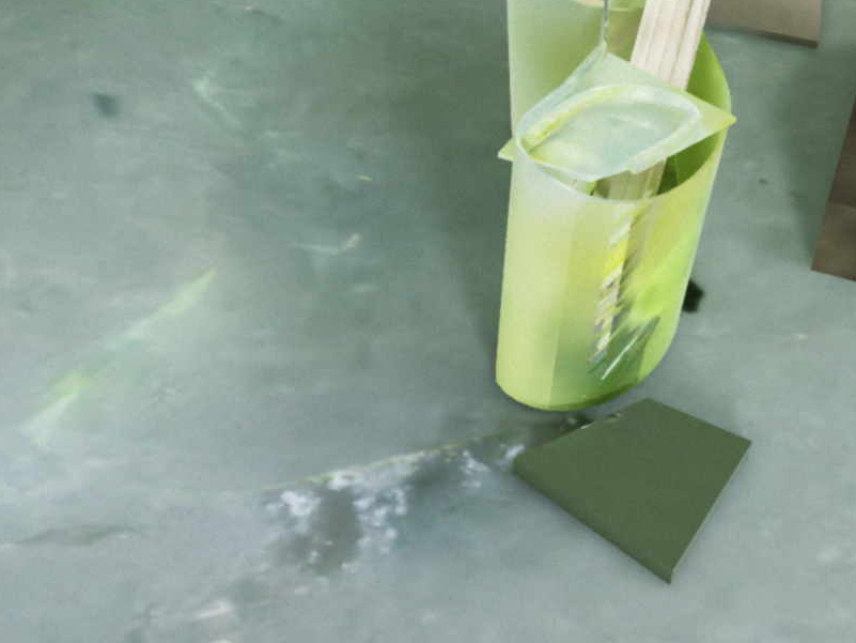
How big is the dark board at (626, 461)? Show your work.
Physical size ≈ 16.7 cm
Opposite edges: (576, 430), (713, 514)
Size in the image = sqrt((713 - 576)^2 + (514 - 430)^2) = 161 px
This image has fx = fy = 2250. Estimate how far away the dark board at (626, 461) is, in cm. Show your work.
Distance from the camera = focal length * physical size / size in the image = 2250 * 16.7 / 161 = 233.4 cm
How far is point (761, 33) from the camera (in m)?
2.80
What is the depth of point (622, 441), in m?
2.31
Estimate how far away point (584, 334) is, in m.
2.28
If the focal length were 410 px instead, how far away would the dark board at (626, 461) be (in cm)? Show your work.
Distance from the camera = focal length * physical size / size in the image = 410 * 16.7 / 161 = 42.5 cm
